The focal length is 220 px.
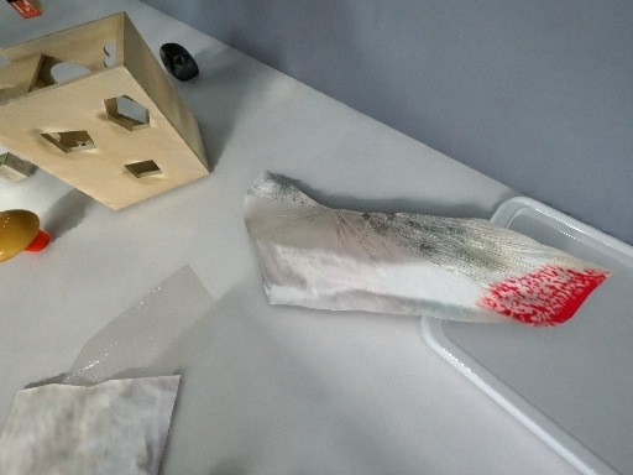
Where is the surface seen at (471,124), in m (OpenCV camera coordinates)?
(0.175, -0.128, 0.244)

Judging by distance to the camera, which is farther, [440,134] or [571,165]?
[440,134]

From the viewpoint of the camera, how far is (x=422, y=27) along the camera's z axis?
0.709 feet

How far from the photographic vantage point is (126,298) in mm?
251

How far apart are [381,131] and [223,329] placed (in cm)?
33.5

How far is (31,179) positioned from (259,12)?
0.468 m

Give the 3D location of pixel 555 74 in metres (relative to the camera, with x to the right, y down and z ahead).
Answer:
(0.195, -0.132, 0.175)

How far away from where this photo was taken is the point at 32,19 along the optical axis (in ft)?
2.288

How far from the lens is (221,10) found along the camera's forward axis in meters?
0.419

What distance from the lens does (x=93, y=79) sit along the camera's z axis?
194 millimetres

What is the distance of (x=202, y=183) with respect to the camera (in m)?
0.315

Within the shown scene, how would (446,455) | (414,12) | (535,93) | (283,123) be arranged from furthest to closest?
1. (283,123)
2. (414,12)
3. (535,93)
4. (446,455)

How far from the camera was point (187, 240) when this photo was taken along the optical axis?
0.276 m

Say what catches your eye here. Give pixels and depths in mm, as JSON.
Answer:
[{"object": "crumpled whitish bag", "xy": [446, 256], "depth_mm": 205}, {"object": "wooden shape sorter box", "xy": [145, 156], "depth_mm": 265}, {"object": "cube", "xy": [33, 9], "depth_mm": 329}]

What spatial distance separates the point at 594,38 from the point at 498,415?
0.288 m

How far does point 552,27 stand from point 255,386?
37.8 centimetres

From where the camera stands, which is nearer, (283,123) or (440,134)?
(440,134)

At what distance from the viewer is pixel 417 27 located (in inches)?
8.62
